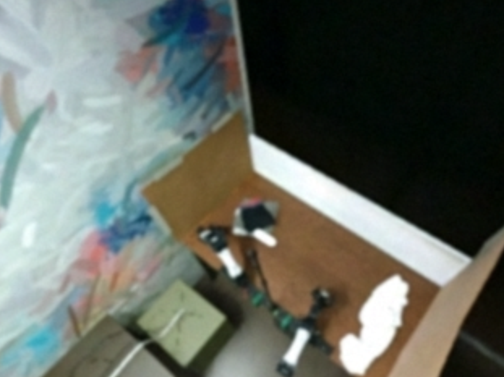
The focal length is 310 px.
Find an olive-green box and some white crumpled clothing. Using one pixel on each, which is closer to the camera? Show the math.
Olive-green box: pixel (205, 330), depth ≈ 212.7 cm
White crumpled clothing: pixel (360, 353), depth ≈ 180.4 cm
Comparison: 180.4 < 212.7
Closer to the camera: white crumpled clothing
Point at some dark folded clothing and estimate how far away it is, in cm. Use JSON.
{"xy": [253, 211], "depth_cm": 220.8}
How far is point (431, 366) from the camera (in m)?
1.160
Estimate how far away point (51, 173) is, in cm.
125.6
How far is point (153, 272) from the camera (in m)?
2.192
